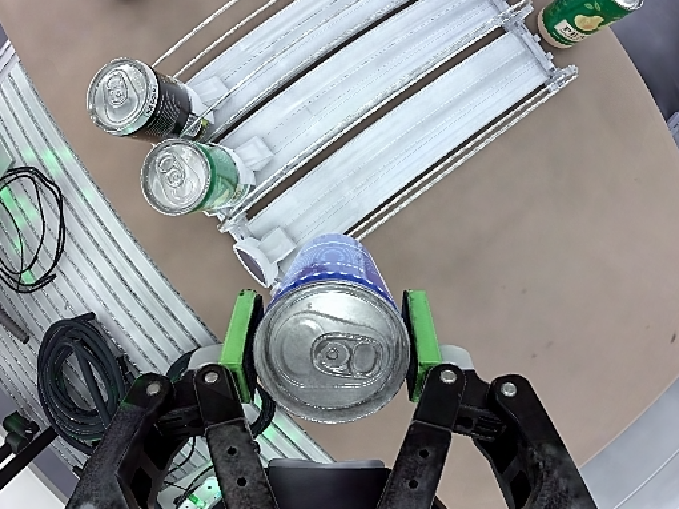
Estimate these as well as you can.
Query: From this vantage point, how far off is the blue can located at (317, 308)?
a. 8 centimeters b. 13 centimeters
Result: b.
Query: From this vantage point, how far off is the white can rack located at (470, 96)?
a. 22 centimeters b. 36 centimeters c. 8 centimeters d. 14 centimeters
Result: b.
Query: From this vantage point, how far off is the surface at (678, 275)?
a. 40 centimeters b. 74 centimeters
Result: a.
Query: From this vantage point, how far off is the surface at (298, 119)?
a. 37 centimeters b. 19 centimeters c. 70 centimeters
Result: a.
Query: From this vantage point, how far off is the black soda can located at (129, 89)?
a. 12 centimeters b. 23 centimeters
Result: b.
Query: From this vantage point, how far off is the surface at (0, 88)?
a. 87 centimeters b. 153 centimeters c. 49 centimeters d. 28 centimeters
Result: c.
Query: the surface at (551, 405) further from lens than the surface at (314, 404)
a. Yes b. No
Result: a.
